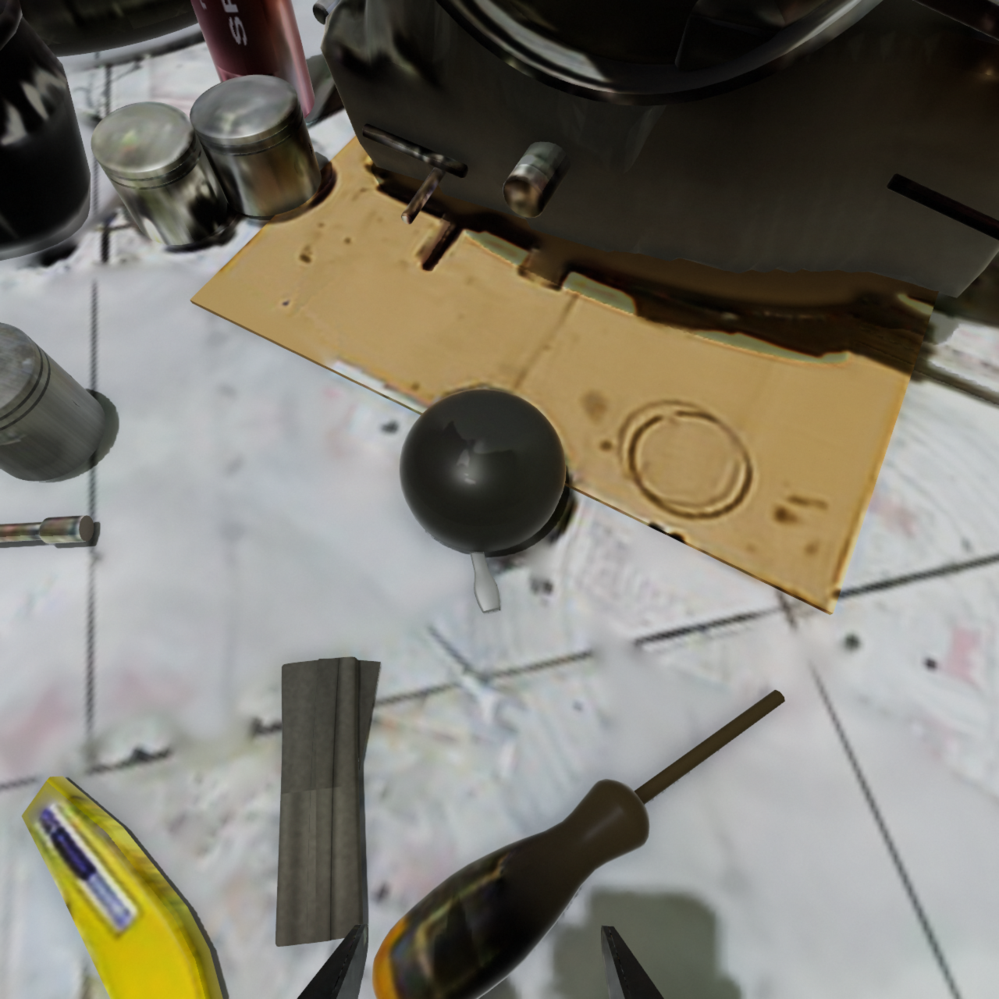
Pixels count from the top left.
> how far in front of the tool tip is the dark grey dome, along the approach
(A) 130 millimeters
(B) 64 millimeters
A
> In the hand cam, gripper up or down to aim squarely at the yellow utility knife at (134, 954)?
(A) up
(B) down
B
> What three-part shift, in the hand's frame, reaches the brown cardboard sheet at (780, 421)?
(A) 148 millimeters right, then 130 millimeters down, then 184 millimeters forward
(B) 148 millimeters left, then 130 millimeters down, then 184 millimeters forward
(C) 148 millimeters left, then 130 millimeters up, then 184 millimeters forward
(D) 148 millimeters right, then 130 millimeters up, then 184 millimeters forward
D
> Move the end effector until it points at the dark grey dome — how far in each direction, sideways and vertical?
(A) 2 millimeters right, then 107 millimeters down
(B) 2 millimeters right, then 107 millimeters up
B
> How far are you from the dark grey block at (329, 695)? Measure from the fingertips.
(A) 208 millimeters
(B) 132 millimeters
B
> I'm the arm. In my wrist camera, how far is the small piston at (163, 200) above or below where I'm pointing?
(A) 253 millimeters up
(B) 253 millimeters down
A
